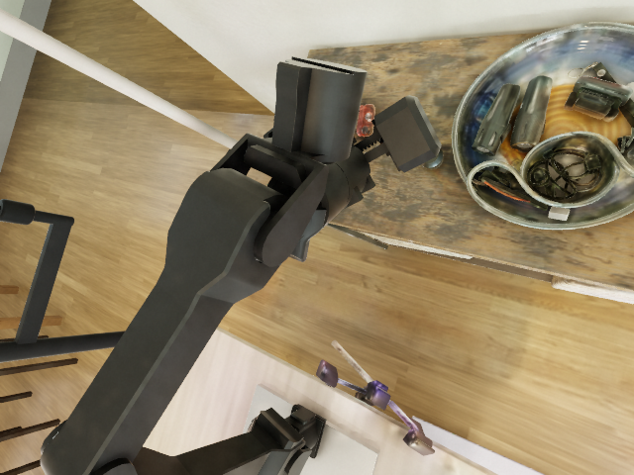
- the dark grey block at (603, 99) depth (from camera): 44.6 cm
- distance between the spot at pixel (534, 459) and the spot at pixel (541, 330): 39.2 cm
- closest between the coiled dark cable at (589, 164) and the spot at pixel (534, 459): The coiled dark cable at (589, 164)
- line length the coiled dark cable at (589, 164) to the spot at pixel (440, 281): 85.9 cm
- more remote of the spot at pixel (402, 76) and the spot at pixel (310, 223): The spot at pixel (402, 76)
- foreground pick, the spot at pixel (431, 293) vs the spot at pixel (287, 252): The spot at pixel (287, 252)
